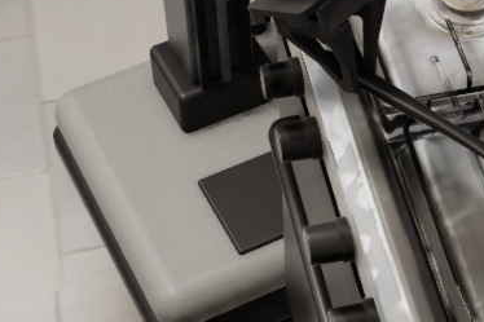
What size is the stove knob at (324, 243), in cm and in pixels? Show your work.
Physical span: about 4.1 cm
Endpoints: (305, 249), (351, 237)
Span in the image = sqrt((351 - 305)^2 + (249 - 237)^2) = 48 px
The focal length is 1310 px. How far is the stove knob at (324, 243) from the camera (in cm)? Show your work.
Depth = focal length * physical span / span in the image = 1310 * 4.1 / 48 = 111.9 cm
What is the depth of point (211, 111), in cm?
201.5
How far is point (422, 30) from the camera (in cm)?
120.4
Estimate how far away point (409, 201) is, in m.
1.074
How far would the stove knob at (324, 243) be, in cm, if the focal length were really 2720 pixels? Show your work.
Depth = focal length * physical span / span in the image = 2720 * 4.1 / 48 = 232.3 cm
